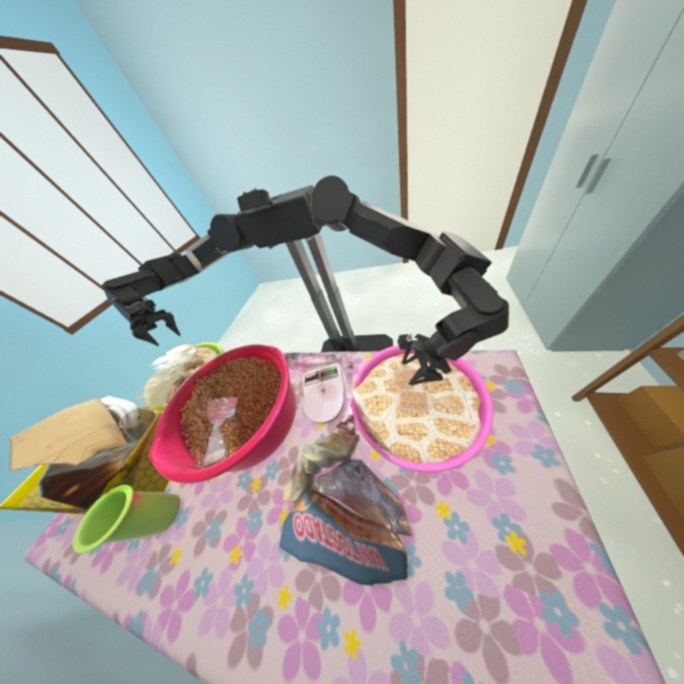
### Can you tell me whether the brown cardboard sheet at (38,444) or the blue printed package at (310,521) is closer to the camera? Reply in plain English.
Between the brown cardboard sheet at (38,444) and the blue printed package at (310,521), the one closer to the camera is the blue printed package.

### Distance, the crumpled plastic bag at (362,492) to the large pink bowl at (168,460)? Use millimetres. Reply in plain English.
Measured point to point, the crumpled plastic bag at (362,492) and the large pink bowl at (168,460) are 505 mm apart.

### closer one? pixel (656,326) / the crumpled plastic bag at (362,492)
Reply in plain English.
In the comparison between pixel (656,326) and the crumpled plastic bag at (362,492), the closer to the camera is the crumpled plastic bag at (362,492).

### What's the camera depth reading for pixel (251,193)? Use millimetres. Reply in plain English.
Looking through the camera, pixel (251,193) is about 541 mm away.

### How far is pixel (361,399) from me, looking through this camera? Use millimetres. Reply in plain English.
Pixel (361,399) appears at a camera distance of 530 mm.

